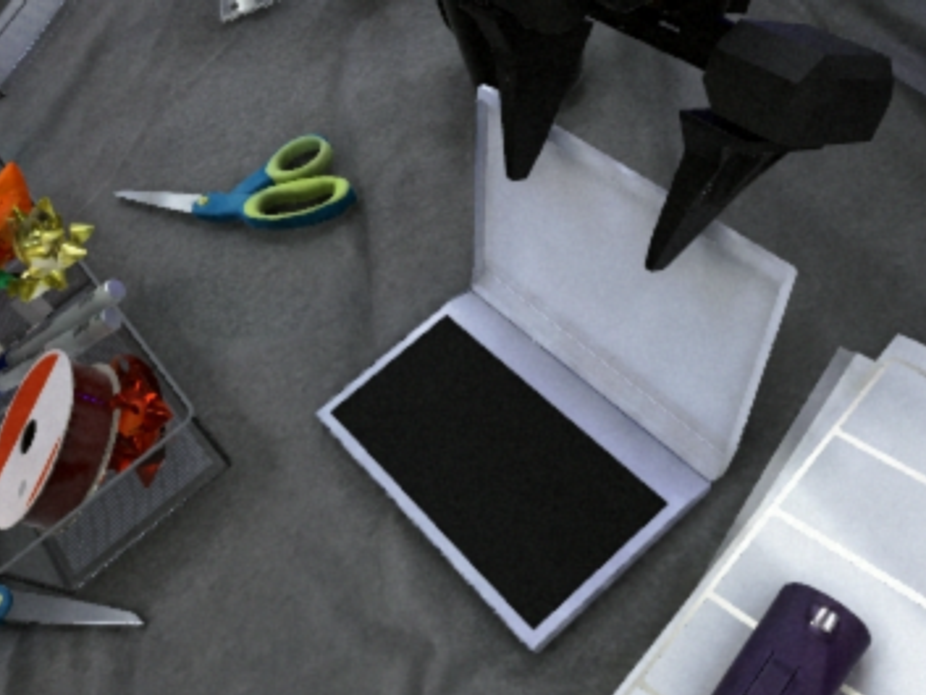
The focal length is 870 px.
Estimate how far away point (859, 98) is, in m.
0.284
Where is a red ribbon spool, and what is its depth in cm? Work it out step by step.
Position in the image: (38, 444)
Opposite edges: (28, 524), (80, 362)
Size in the image = √((80 - 28)² + (524 - 362)²) = 170 px
Actual size ≈ 8.9 cm
Depth = focal length · actual size / size in the image = 870 · 8.9 / 170 = 45.5 cm
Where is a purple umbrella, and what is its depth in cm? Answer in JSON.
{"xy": [811, 641], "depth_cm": 33.9}
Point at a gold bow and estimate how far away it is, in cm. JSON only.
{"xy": [27, 239], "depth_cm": 52.6}
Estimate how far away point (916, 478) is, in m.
0.395
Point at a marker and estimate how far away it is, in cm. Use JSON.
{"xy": [80, 334], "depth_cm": 50.2}
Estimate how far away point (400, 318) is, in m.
0.527
